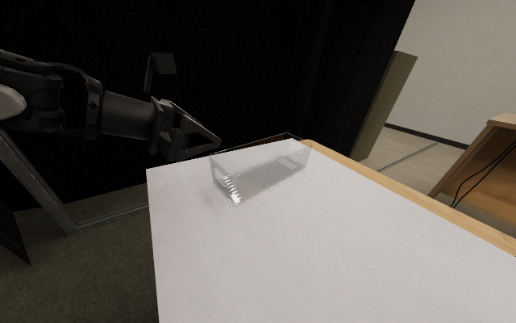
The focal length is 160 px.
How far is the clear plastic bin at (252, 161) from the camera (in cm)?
40.3
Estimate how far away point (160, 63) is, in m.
0.20
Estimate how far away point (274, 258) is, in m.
0.23
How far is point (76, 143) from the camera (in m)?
0.99
